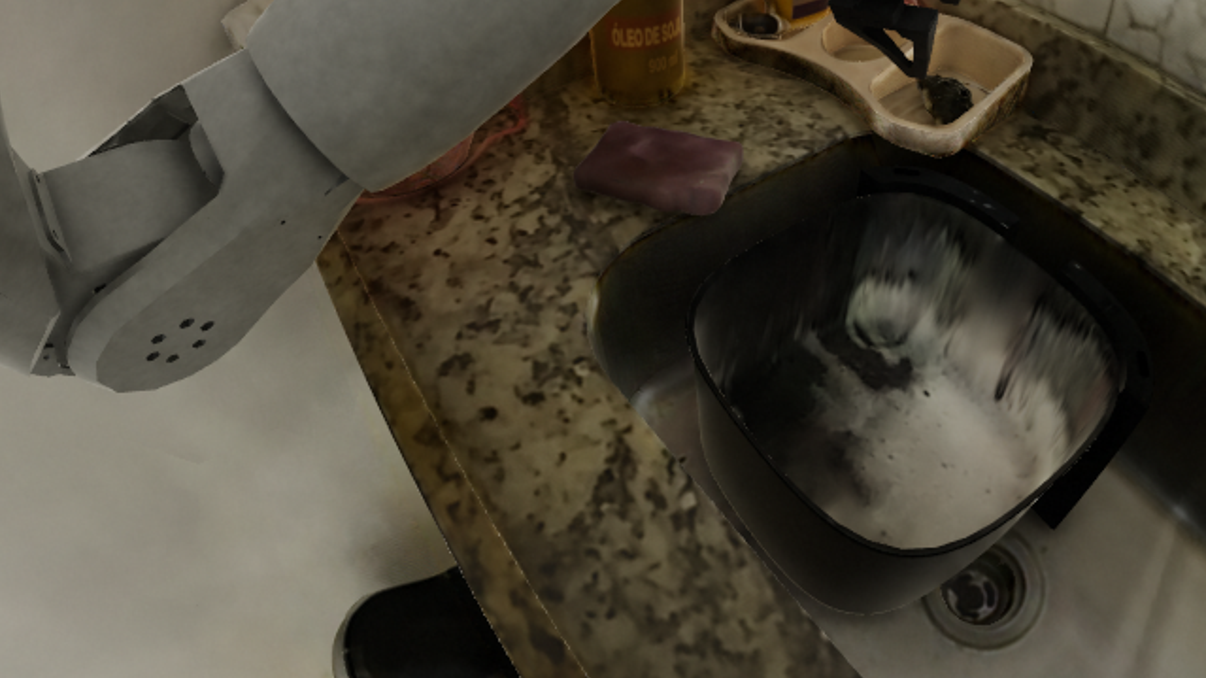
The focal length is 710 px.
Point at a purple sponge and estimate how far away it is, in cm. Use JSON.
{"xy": [655, 161], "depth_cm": 44.2}
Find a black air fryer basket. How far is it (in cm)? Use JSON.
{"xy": [895, 440], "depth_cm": 45.1}
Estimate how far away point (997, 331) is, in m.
0.430
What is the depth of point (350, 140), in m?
0.265
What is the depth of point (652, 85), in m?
0.507
